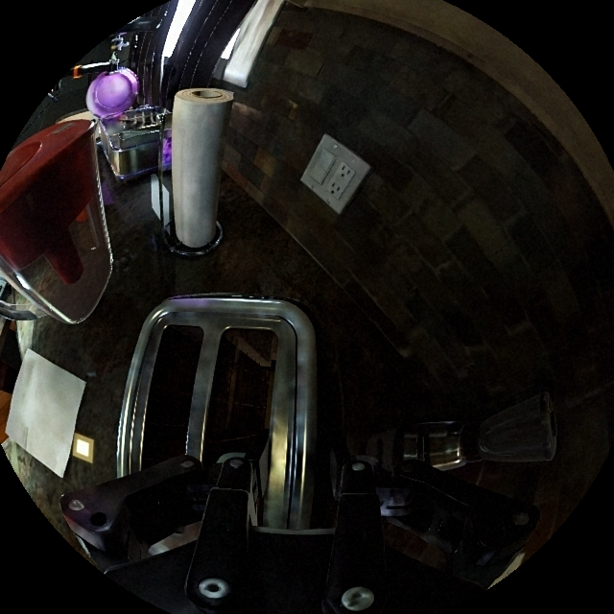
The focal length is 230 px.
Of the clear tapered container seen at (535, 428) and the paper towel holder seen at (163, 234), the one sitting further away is the paper towel holder.
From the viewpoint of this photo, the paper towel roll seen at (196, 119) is 19.0 centimetres away.
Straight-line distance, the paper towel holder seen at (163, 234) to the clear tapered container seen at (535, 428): 66.8 centimetres.
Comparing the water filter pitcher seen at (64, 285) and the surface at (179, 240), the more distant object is the surface at (179, 240).
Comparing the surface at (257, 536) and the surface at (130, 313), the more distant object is the surface at (130, 313).
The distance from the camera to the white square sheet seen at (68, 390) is 19.4 centimetres.
